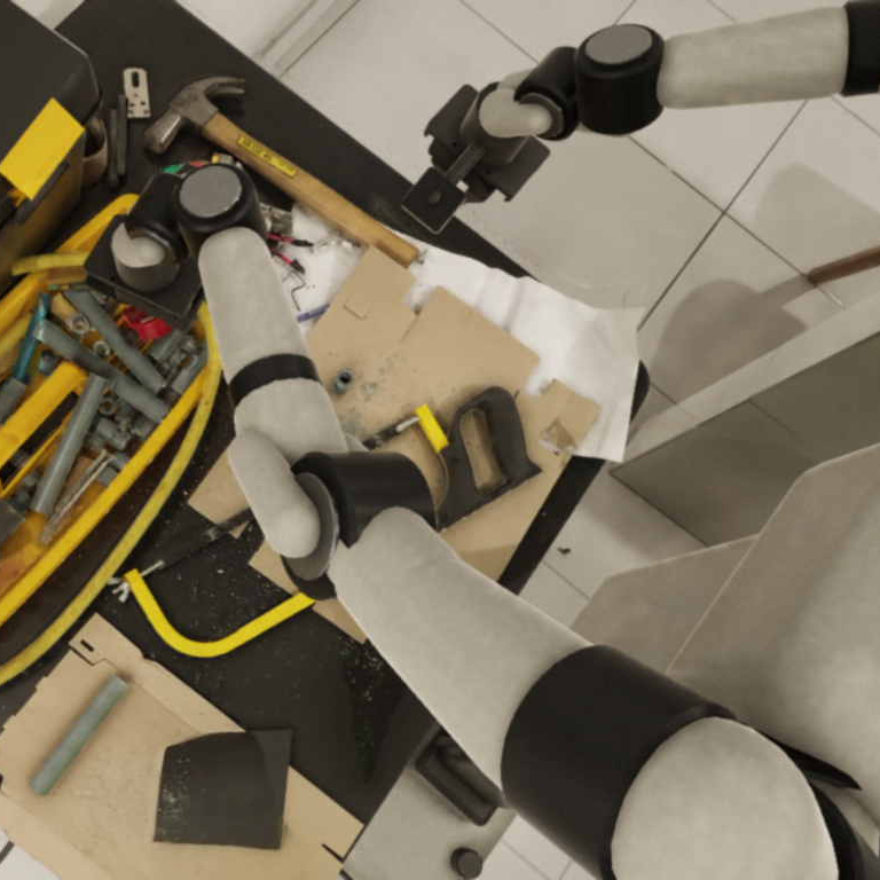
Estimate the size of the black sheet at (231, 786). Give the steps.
Physical size ~ 11.6 cm
Edge pixels: (160, 782), (286, 790)
Size in the image = sqrt((286 - 160)**2 + (790 - 782)**2) = 126 px
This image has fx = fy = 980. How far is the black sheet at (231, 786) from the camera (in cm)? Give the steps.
Distance = focal length * physical size / size in the image = 980 * 11.6 / 126 = 90.2 cm
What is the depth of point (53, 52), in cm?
80.2
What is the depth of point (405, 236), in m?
1.091
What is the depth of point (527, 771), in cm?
40.9
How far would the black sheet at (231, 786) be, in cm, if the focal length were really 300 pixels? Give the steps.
Distance = focal length * physical size / size in the image = 300 * 11.6 / 126 = 27.6 cm
